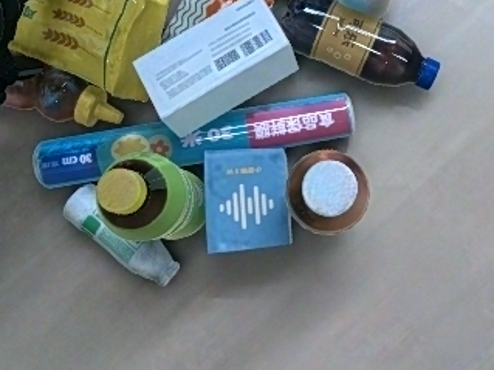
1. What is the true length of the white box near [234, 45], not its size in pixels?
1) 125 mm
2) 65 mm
1) 125 mm
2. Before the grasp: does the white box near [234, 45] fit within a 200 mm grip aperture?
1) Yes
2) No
1) Yes
